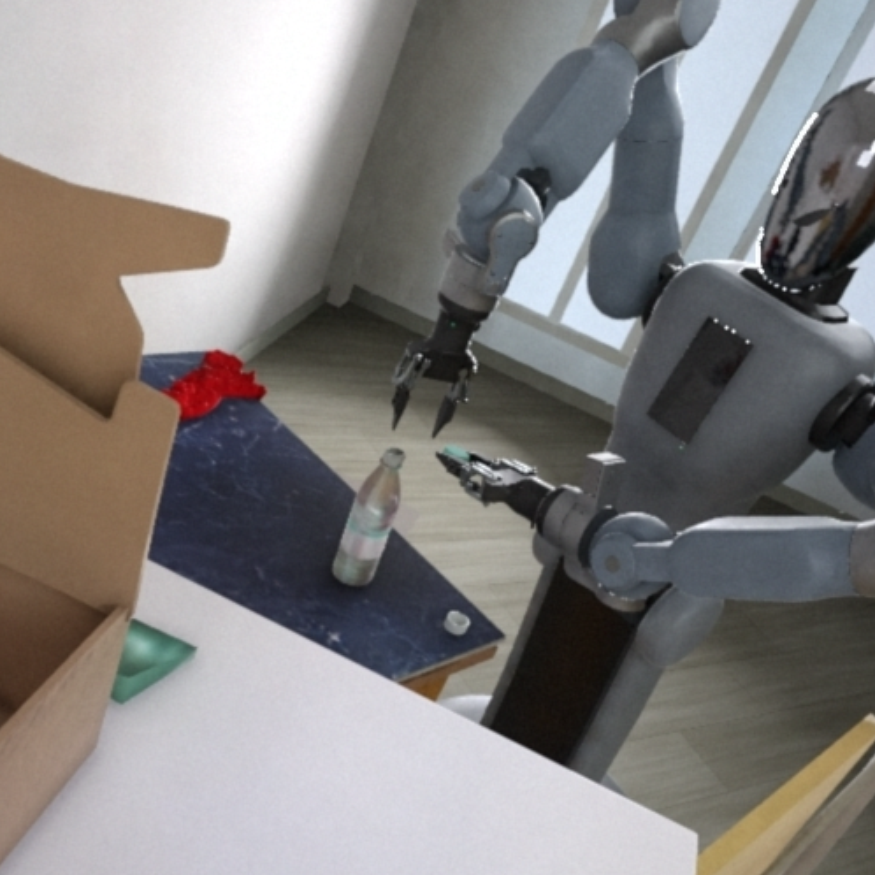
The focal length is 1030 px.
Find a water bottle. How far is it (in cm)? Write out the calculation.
Pixel: (361, 559)
Edges: (349, 584), (395, 448)
Span in pixels = √((395 − 349)² + (584 − 448)²) = 144 px
True span ≈ 20.7 cm
Distance = focal length × true span ÷ span in pixels = 1030 × 20.7 ÷ 144 = 148.1 cm
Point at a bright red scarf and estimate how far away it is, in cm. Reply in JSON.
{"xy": [215, 385], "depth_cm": 173.4}
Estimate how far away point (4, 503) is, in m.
0.476
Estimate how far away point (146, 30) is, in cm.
197.5
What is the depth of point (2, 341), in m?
0.462
